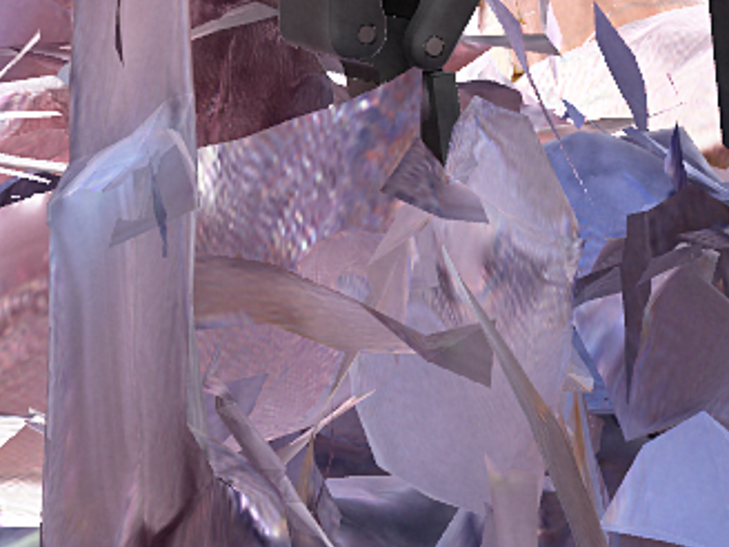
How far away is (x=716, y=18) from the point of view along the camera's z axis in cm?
163.8

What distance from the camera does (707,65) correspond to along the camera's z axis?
1.85 meters

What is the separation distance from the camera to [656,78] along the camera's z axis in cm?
185.6

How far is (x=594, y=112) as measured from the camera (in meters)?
1.87

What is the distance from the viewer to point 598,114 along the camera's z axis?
1866mm

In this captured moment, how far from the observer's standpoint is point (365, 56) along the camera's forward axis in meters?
1.56

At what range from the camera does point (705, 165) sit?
5.319ft

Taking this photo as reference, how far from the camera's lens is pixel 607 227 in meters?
1.58
